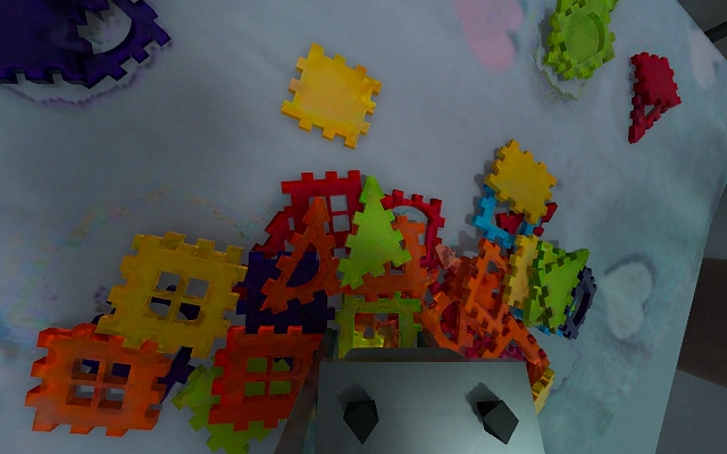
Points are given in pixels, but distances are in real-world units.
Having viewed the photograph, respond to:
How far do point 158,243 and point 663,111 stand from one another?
0.408 metres

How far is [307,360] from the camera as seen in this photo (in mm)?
111

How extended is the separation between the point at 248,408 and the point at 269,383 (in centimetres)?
1.5

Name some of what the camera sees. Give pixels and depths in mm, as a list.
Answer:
- purple toy tile [177,367]: 107 mm
- orange window [226,387]: 104 mm

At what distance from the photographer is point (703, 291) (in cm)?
27.7

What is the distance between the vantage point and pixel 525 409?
2.6cm

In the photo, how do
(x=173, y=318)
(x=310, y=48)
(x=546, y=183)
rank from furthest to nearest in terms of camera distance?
(x=546, y=183)
(x=310, y=48)
(x=173, y=318)

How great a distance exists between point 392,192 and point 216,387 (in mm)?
140

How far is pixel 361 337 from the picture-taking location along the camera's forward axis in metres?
0.127

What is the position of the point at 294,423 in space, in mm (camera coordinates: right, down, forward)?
(-21, 61, 65)

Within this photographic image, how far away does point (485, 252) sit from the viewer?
0.134 metres

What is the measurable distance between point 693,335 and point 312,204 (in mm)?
507

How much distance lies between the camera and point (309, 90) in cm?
12.4

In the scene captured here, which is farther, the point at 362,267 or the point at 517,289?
the point at 517,289

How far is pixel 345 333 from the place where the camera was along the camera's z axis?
0.122 m

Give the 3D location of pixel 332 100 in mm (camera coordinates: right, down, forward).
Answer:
(-19, -76, 127)

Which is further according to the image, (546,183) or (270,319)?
(546,183)

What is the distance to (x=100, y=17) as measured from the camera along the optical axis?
0.329 ft
